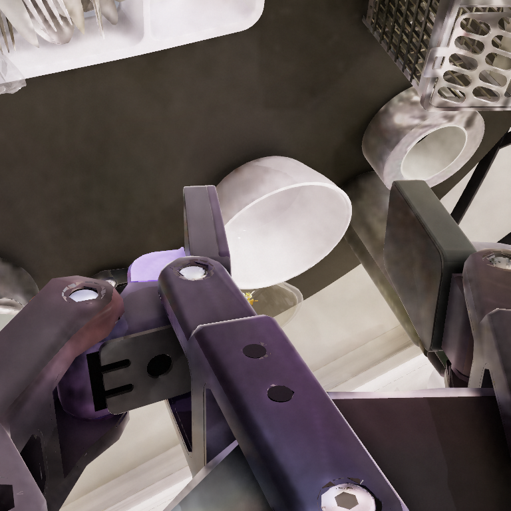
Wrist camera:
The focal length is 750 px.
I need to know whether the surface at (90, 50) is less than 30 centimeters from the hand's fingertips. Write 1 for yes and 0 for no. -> 0
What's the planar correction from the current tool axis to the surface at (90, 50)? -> left: 8.7 centimeters, down: 5.9 centimeters
